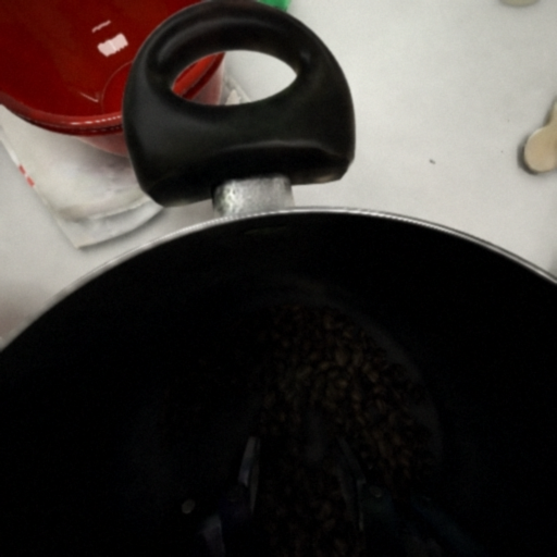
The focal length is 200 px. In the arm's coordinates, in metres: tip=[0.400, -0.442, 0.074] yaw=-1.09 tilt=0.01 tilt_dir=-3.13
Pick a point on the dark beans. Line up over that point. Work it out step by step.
Dark beans: pixel (288, 448)
Going straight down, the gripper lands at: (294, 440)
Gap right in the image: about -0.005 m
Gap up in the image: about -0.005 m
Image right, in the arm's axes = (cos(yaw), sin(yaw)) = (cos(-1.09), sin(-1.09)) = (0.462, -0.887)
Image up, in the arm's axes = (-sin(yaw), cos(yaw)) = (0.887, 0.462)
Move = gap right * image right + gap up * image up = -0.005 * (0.462, -0.887) + (-0.005) * (0.887, 0.462) = (-0.007, 0.002) m
Target = tip + move = (0.400, -0.442) + (-0.007, 0.002) = (0.393, -0.440) m
Length of the move = sqrt((-0.007)^2 + 0.002^2) = 0.007 m
Already lined up (within 0.02 m)? 0.007 < 0.02, so yes
